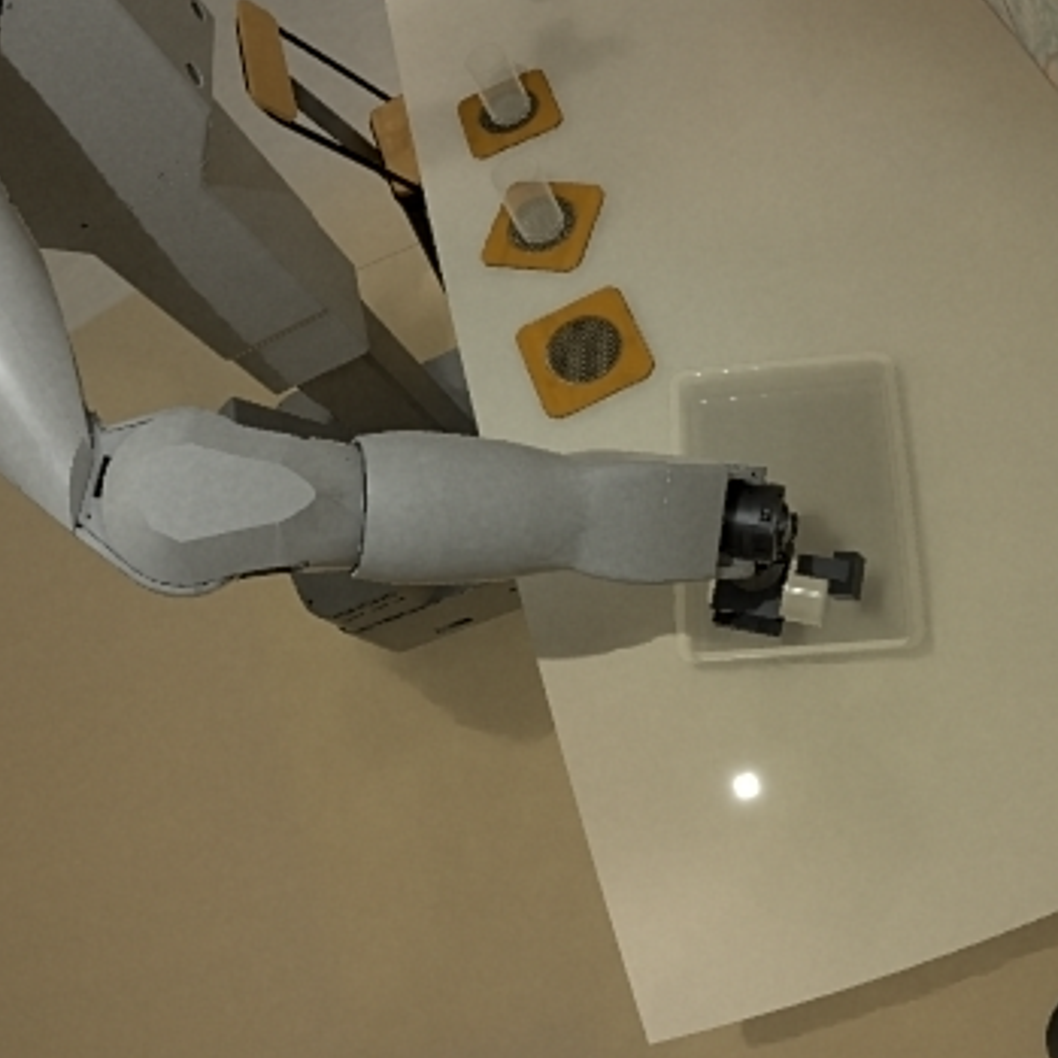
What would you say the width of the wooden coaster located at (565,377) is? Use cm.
14.4

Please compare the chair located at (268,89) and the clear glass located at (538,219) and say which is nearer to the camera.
clear glass

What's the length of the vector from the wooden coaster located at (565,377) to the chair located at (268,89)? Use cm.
82.7

